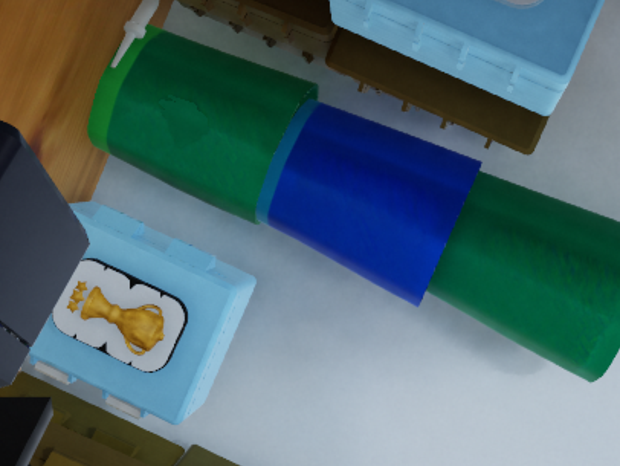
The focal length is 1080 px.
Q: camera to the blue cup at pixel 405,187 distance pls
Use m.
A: About 0.596 metres.
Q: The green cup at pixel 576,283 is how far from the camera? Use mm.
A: Around 577 millimetres.
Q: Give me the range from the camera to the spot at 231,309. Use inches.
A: About 24.9 inches.
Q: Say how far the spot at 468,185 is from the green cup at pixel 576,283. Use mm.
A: approx 80 millimetres
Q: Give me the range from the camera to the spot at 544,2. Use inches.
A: Roughly 18.6 inches from the viewpoint.
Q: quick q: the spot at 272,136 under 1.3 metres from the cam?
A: Yes.
